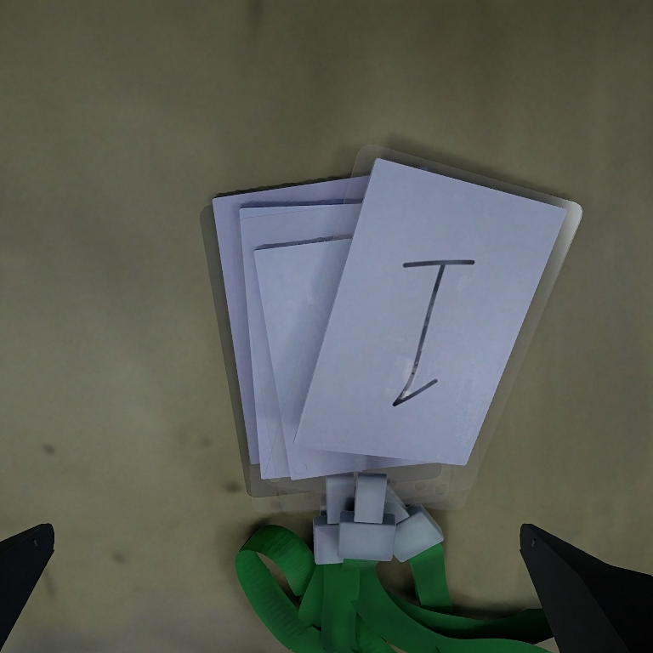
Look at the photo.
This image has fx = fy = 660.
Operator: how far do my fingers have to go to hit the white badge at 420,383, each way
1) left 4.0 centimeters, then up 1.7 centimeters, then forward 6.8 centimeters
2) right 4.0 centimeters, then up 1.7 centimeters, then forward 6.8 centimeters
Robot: 2
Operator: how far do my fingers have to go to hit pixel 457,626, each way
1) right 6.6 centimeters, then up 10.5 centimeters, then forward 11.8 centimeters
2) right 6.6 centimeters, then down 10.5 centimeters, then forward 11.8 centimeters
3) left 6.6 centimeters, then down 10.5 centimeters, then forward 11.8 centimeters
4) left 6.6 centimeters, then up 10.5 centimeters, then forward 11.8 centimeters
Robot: 2
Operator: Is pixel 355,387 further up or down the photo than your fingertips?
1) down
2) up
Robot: 2
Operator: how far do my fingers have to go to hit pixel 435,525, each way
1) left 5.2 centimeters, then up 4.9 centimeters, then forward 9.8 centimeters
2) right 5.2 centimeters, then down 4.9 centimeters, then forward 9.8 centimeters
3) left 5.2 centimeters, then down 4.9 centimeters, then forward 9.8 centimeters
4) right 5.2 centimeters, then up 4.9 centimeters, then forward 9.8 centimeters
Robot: 2
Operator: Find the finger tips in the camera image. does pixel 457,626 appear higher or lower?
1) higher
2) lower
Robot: 2
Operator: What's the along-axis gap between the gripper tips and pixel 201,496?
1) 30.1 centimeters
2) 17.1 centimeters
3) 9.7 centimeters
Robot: 3
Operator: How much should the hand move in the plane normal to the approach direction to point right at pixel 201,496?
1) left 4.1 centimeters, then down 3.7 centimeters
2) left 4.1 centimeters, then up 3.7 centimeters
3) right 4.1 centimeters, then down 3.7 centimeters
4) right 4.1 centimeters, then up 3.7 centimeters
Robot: 1
